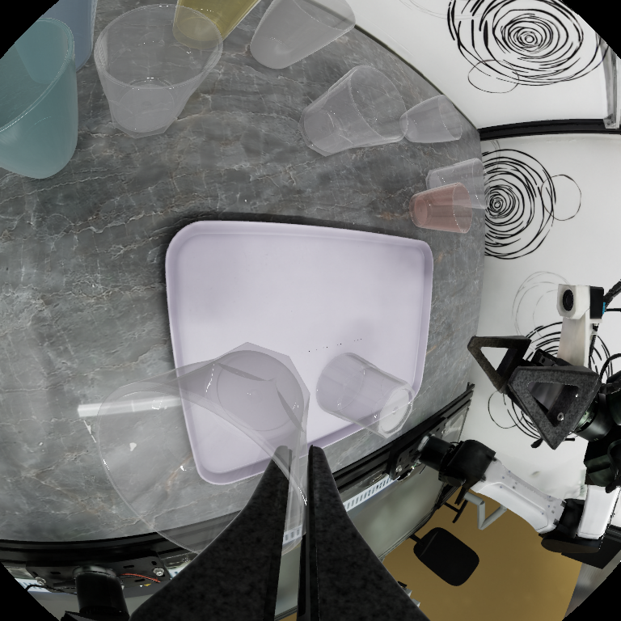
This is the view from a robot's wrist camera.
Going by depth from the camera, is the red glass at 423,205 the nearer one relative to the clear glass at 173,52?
No.
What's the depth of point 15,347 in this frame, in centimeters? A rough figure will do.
13
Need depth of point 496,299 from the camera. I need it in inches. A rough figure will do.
25
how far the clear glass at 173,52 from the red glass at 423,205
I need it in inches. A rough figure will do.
14
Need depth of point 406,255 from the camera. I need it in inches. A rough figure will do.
15
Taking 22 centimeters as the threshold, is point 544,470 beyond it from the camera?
Yes.
